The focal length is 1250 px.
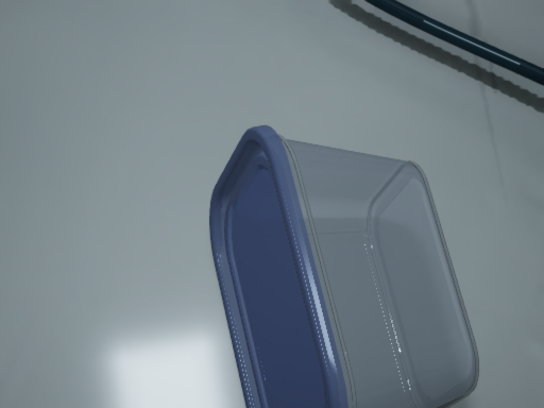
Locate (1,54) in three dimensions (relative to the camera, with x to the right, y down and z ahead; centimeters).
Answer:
(-14.7, -8.1, 67.8)

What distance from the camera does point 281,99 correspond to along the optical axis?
0.67 m

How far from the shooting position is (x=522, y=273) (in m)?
0.64

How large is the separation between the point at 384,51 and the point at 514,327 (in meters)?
0.17

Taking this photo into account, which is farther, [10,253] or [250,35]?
[250,35]

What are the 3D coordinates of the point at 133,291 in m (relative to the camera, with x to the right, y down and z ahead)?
(-0.070, 0.045, 0.632)

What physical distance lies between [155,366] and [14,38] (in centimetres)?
20.0

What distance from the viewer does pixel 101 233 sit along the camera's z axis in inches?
25.31

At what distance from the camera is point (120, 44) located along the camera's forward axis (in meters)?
0.68

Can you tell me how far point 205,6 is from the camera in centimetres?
69.3

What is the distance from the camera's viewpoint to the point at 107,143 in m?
0.66

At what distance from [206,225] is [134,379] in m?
0.09

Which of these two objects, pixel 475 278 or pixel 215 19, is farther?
pixel 215 19

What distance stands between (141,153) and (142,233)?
0.147ft

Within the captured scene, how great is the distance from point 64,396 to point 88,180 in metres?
0.12

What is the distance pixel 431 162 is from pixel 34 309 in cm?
22.1

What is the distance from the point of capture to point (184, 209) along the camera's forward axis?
2.130ft

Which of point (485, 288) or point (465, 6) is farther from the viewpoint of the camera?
point (465, 6)

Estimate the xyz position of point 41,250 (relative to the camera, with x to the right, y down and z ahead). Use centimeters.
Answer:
(-11.8, 2.4, 63.9)

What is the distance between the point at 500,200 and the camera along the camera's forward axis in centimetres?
65.7

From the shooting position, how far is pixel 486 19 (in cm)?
69.6
